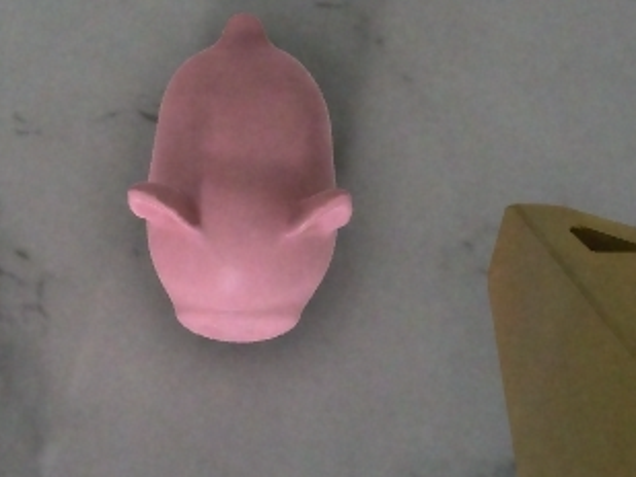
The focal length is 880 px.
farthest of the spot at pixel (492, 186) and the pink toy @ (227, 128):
spot at pixel (492, 186)
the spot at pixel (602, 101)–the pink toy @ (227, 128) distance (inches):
3
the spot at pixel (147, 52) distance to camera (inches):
6
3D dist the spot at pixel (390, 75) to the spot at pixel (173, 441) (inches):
3
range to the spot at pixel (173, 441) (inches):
6
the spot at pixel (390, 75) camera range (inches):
7
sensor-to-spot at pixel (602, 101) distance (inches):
7
